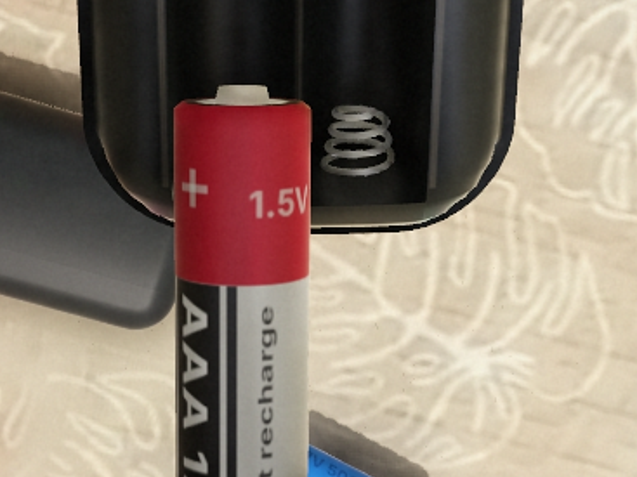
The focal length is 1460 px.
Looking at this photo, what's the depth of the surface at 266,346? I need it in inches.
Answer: 4.2
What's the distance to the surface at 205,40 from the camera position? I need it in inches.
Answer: 5.2
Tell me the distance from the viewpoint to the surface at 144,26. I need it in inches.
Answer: 4.7
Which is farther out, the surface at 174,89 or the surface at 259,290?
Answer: surface at 174,89
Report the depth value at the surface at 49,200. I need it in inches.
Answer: 13.2
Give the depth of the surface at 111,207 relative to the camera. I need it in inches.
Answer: 13.3
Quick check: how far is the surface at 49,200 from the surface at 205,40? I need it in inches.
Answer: 8.3
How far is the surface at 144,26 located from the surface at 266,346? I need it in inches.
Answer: 1.2
